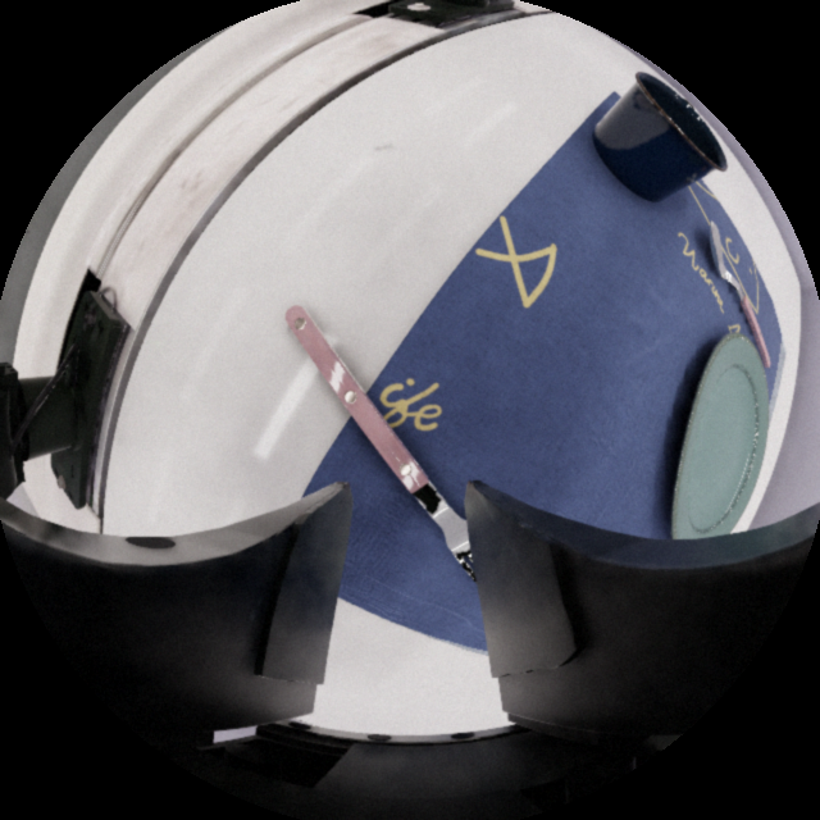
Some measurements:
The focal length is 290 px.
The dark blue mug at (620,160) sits 25.9 centimetres from the gripper's fingertips.
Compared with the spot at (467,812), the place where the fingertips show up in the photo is higher.
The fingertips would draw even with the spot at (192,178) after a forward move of 14.9 centimetres.
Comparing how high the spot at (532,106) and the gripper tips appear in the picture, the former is higher.
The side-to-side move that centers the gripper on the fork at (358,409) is 2.5 centimetres left.
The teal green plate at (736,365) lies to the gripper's right.
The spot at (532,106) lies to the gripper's right.
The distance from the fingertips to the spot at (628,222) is 23.3 centimetres.
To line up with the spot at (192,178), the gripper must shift left.
